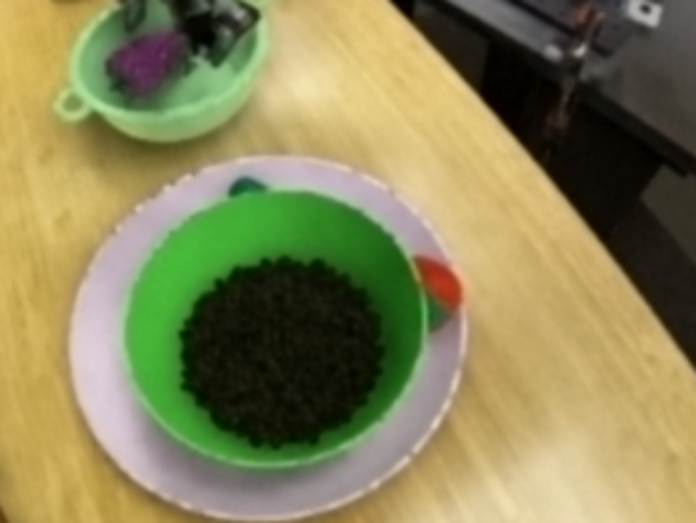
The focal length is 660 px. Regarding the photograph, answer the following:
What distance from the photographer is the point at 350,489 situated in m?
0.35

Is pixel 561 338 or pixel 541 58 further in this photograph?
pixel 541 58

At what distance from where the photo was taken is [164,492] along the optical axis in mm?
342

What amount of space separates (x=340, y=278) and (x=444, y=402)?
0.10 metres

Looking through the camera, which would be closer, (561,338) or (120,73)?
(561,338)

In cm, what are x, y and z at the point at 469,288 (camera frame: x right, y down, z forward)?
(7.9, 1.8, 42.4)

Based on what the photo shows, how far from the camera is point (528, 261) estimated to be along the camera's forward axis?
1.420ft

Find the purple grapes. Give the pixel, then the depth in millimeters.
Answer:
(137, 63), 476 millimeters

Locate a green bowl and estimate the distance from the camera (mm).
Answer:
(169, 281), 371 mm

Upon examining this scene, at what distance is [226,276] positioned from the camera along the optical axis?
402mm

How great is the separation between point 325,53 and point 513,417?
32.9 centimetres

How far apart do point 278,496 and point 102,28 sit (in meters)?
0.39

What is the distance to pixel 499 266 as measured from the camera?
0.43 m

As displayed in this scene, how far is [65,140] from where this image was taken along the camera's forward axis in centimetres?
49.1

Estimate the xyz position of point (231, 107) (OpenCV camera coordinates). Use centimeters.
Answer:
(-8.4, -11.2, 46.4)

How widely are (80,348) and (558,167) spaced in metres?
1.14

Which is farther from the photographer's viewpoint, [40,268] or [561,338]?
[40,268]

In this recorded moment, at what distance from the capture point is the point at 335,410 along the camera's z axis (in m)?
0.35

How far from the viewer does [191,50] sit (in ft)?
1.45
